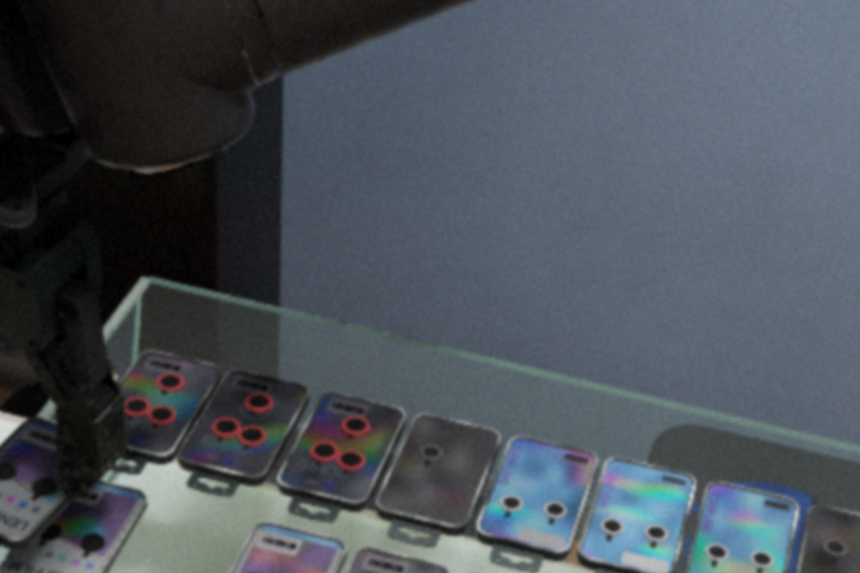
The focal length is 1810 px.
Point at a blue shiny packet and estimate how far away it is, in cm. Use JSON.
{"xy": [623, 536], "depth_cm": 102.1}
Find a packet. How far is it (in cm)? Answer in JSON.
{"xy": [22, 492], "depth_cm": 97.1}
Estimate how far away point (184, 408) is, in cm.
108.9
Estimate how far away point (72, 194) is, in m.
1.515
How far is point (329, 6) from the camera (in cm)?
74.5
